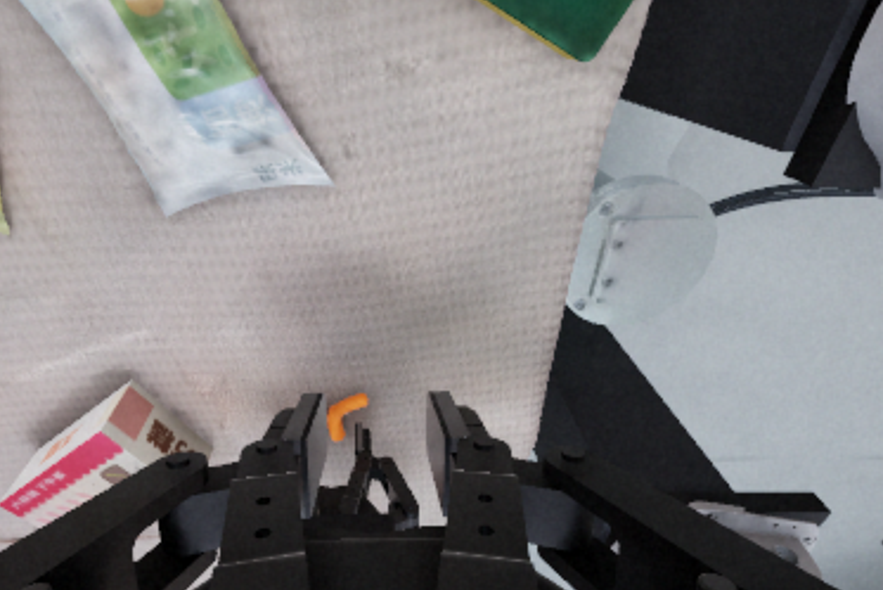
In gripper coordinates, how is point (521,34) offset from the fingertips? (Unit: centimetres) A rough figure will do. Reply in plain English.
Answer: 8 centimetres right, 17 centimetres up and 18 centimetres forward, relative to the hand.
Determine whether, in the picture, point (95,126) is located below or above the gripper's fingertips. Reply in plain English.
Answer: In the picture, point (95,126) is above the gripper's fingertips.
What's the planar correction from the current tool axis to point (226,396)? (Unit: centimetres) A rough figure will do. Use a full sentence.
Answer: It's 13 centimetres left and 9 centimetres down in the gripper's frame.
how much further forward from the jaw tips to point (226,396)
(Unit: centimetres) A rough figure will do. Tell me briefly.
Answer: Roughly 26 centimetres.
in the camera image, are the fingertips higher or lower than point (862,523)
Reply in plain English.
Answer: In the camera image, the fingertips appear higher than point (862,523).
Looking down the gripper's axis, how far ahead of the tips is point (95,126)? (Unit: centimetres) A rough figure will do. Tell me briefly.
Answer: 19 centimetres.
